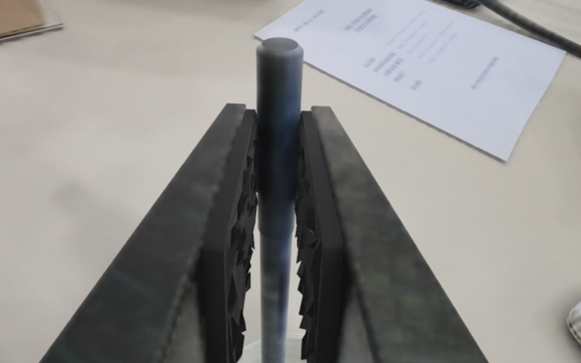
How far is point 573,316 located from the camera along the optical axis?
0.923 ft

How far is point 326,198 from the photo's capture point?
0.050 meters

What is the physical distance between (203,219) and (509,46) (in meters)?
0.548

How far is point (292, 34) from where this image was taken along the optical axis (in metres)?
0.491

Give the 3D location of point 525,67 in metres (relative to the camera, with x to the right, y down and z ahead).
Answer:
(0.259, -0.127, 0.472)

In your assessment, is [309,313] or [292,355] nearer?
[309,313]

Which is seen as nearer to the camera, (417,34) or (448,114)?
(448,114)

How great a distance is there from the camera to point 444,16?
1.739ft

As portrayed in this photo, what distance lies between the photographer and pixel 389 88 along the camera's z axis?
1.440 ft

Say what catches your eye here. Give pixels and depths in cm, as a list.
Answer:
- white paper sheet (382, 46): 48.5 cm
- thin dark pen (274, 281): 11.1 cm

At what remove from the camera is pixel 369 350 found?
0.095 feet

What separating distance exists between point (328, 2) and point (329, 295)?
0.553 meters

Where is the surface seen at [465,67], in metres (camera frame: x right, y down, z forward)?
(0.192, -0.125, 0.468)

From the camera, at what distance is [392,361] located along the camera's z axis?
0.027 metres

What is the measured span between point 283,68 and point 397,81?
0.399 m

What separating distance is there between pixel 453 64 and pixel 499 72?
0.049 metres

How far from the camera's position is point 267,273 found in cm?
10.9

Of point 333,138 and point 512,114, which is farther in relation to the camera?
point 512,114
